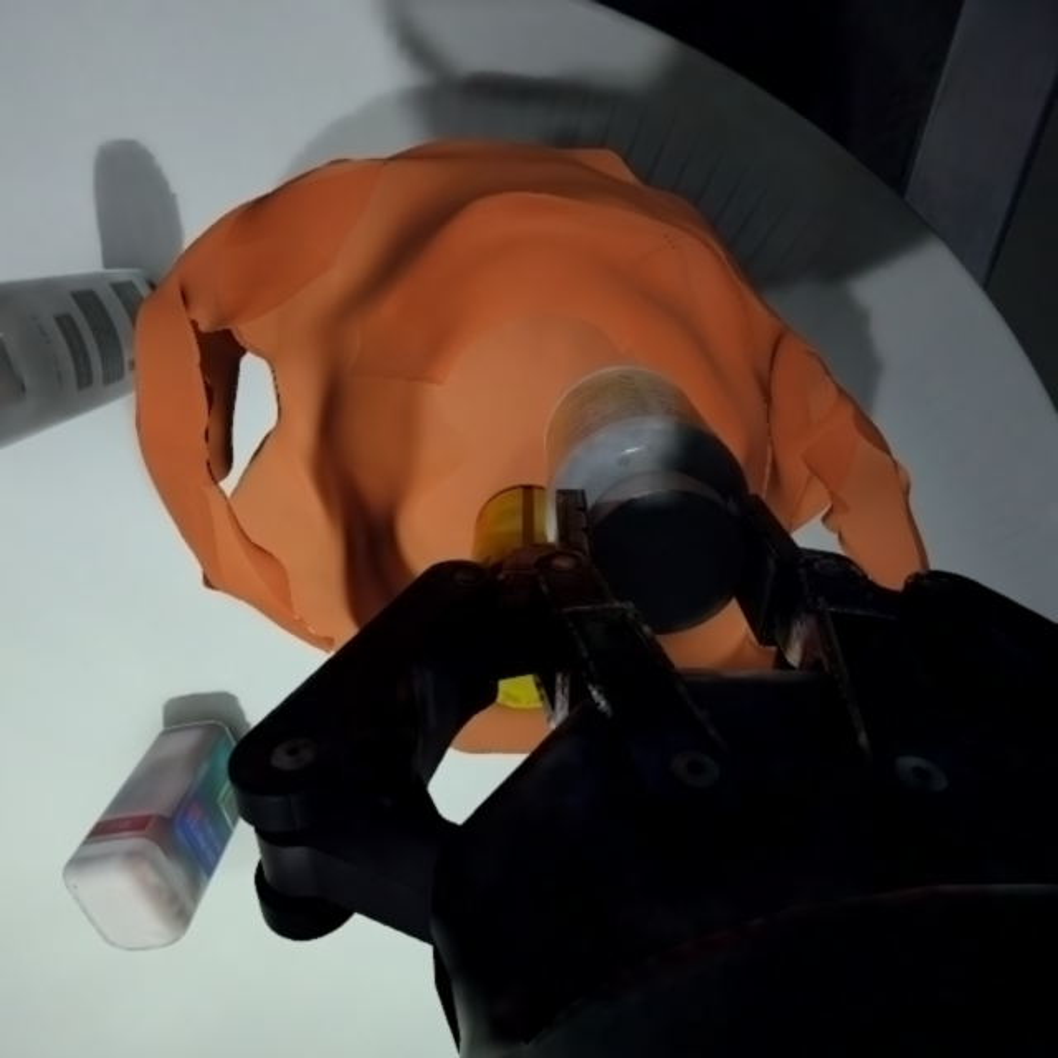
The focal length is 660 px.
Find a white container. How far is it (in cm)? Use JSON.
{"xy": [171, 855], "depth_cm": 30.5}
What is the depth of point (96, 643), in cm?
34.9
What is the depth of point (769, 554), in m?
0.14
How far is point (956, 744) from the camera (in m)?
0.08
